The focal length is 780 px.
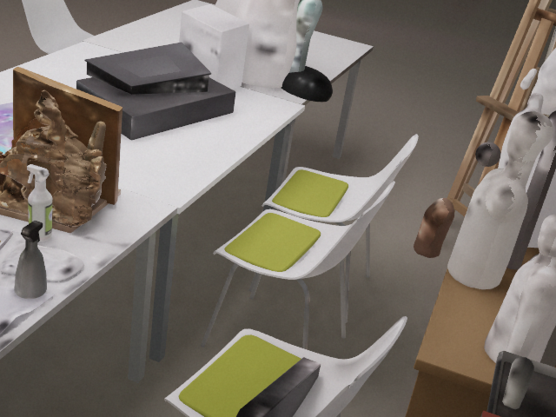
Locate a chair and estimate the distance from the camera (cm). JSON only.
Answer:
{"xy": [325, 246], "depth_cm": 306.7}

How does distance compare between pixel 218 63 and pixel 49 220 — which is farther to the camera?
pixel 218 63

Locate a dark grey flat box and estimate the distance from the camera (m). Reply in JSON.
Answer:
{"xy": [155, 63], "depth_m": 3.294}

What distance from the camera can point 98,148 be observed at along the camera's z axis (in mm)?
2372

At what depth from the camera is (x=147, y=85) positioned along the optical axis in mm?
3169

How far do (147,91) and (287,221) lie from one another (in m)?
0.775

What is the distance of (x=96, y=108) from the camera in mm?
2403

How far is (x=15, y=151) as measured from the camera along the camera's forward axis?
2.423 metres

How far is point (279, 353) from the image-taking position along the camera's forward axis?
8.007ft

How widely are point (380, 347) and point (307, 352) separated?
33.3 centimetres

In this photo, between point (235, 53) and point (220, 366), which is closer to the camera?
point (220, 366)

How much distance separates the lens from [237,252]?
291.6cm

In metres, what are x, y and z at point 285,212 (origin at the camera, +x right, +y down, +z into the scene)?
(0.032, 0.017, 3.339)

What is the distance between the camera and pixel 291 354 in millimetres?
2442

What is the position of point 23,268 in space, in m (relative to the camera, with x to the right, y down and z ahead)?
(-0.660, 0.157, 2.037)

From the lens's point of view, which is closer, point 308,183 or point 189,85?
point 189,85

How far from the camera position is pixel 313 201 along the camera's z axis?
336.1cm

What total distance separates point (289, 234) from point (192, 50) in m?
1.047

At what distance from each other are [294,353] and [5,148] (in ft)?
4.087
